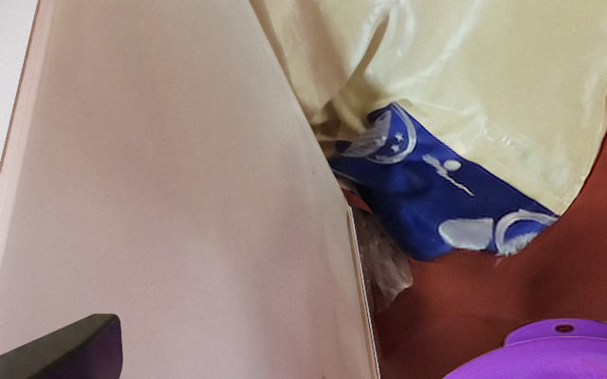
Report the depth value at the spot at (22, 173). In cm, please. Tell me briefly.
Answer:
Maybe 25.6 cm.
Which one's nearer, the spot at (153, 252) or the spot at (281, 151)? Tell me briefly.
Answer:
The spot at (153, 252).
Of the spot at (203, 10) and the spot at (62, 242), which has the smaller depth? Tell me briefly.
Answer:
The spot at (62, 242) is closer.
